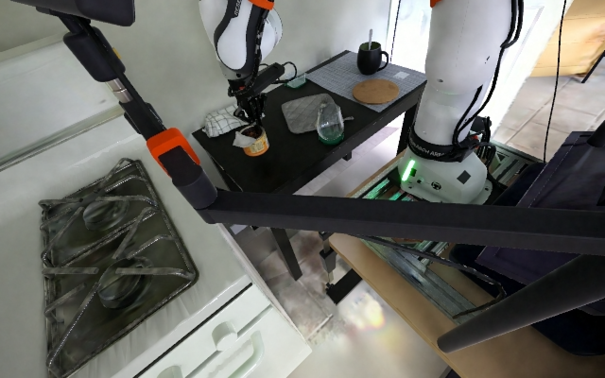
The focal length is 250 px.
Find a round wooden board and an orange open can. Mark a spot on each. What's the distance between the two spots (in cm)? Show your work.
Round wooden board: pixel (370, 89), depth ~ 100.8 cm
Orange open can: pixel (249, 146), depth ~ 76.5 cm
Offset across the image ~ 52.2 cm
Depth offset = 100.8 - 76.5 = 24.3 cm
Straight-line distance = sqrt(offset across the image**2 + depth offset**2) = sqrt(52.2**2 + 24.3**2) = 57.6 cm
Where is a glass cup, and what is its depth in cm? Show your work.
Position in the image: (333, 128)
Edges: (330, 103), (330, 139)
Apparent span = 139 - 103 = 36 px
Actual span ~ 11.9 cm
Distance = focal length * actual span / apparent span = 250 * 11.9 / 36 = 82.6 cm
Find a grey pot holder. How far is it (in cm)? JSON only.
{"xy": [298, 119], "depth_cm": 94.8}
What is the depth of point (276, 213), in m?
0.178
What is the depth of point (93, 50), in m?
0.219
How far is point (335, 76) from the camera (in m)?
1.137
